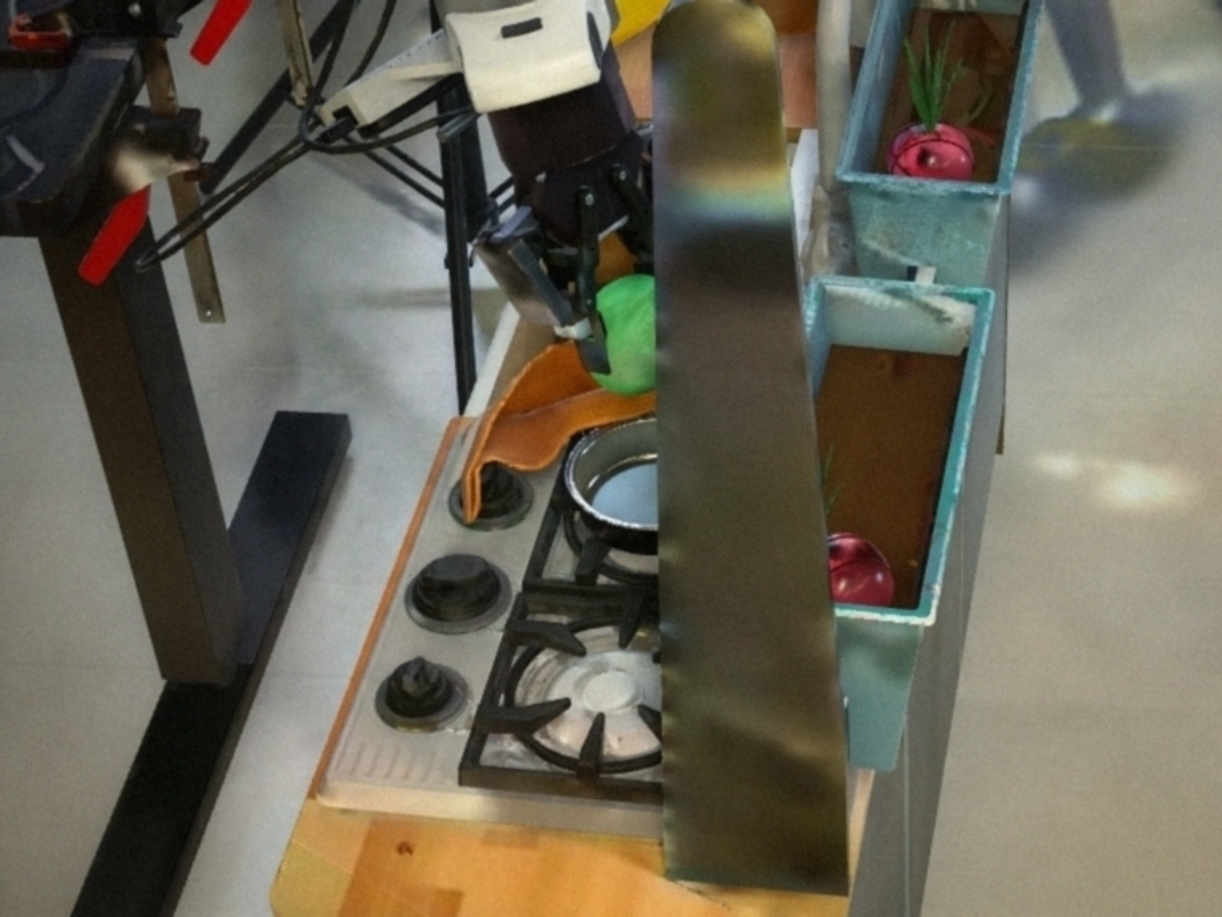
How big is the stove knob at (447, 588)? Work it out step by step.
Real size ≈ 4.9 cm
Edges: (412, 588), (501, 588)
Size in the image = 501 − 412 = 89 px
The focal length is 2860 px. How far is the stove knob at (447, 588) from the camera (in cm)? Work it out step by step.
Distance from the camera = focal length × real size ÷ size in the image = 2860 × 4.9 ÷ 89 = 157.5 cm
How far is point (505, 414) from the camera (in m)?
1.709
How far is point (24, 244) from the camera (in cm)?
285.8
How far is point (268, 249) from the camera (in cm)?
284.1
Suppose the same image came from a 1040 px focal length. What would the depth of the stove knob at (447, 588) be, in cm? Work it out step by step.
Distance from the camera = focal length × real size ÷ size in the image = 1040 × 4.9 ÷ 89 = 57.3 cm
